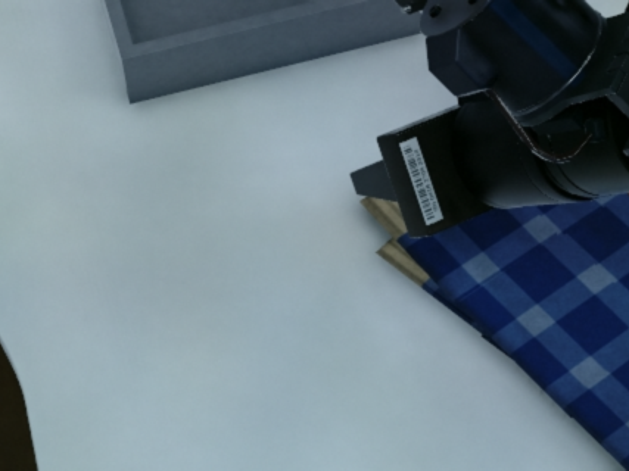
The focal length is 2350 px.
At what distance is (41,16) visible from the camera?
1315 millimetres

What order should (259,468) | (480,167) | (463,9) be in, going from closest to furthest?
1. (463,9)
2. (480,167)
3. (259,468)

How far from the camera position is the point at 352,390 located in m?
1.167

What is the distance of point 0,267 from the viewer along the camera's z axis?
1220 mm

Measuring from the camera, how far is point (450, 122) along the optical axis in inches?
42.46

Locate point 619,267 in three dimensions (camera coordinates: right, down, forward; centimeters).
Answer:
(15.4, 1.6, 118.9)

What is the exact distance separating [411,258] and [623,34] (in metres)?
0.263

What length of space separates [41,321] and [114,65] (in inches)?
6.65

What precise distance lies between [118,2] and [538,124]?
336 mm

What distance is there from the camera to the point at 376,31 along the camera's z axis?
1.282m

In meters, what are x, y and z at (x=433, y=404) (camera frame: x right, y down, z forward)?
(0.059, 0.083, 1.160)

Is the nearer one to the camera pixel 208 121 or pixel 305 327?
pixel 305 327

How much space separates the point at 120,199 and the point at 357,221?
12.7 cm

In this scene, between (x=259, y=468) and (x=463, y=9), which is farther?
(x=259, y=468)

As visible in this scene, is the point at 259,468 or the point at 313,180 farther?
the point at 313,180

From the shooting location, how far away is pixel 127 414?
1.166 metres

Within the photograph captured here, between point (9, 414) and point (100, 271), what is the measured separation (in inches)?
31.26

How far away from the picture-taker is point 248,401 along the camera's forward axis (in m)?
1.167

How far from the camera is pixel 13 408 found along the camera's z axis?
1.987 meters

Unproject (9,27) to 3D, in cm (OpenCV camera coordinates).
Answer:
(-17.0, -11.7, 131.2)

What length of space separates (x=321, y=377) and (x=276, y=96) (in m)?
0.180

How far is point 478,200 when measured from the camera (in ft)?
3.555

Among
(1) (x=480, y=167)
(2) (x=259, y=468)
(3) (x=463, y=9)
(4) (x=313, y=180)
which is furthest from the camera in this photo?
(4) (x=313, y=180)
